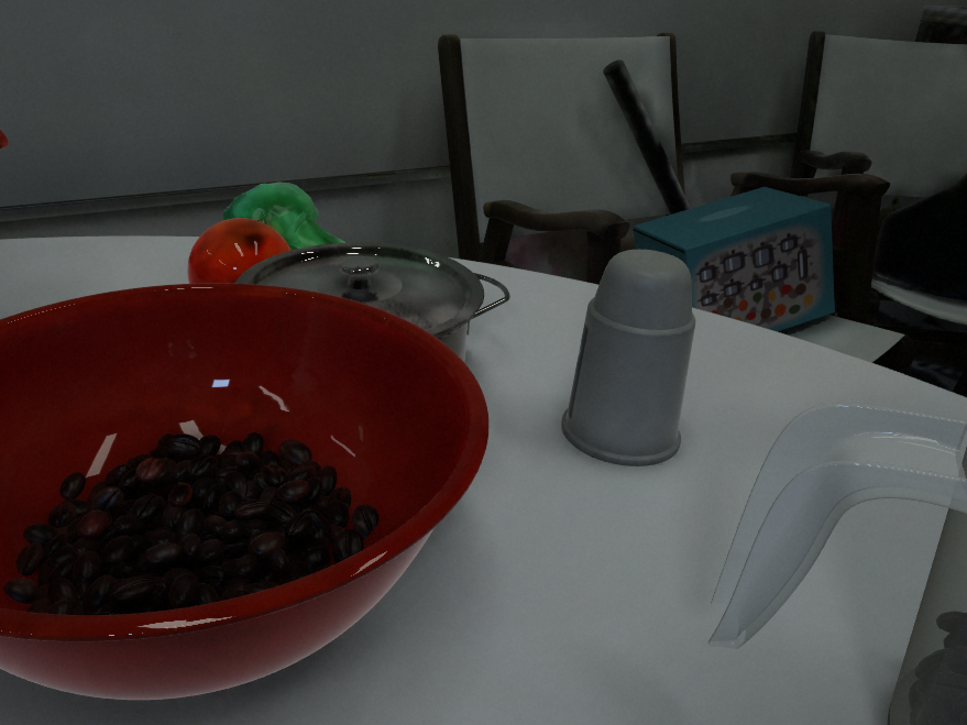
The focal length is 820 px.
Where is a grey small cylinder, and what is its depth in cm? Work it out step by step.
Position in the image: (627, 391)
Edge pixels: (616, 464), (643, 249)
Span in pixels = sqrt((643 - 616)^2 + (464 - 249)^2) = 217 px
Real span: about 7.8 cm
Distance = focal length * real span / span in pixels = 820 * 7.8 / 217 = 29.5 cm
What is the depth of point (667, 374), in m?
0.287
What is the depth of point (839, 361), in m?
0.385
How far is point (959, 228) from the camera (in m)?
1.400
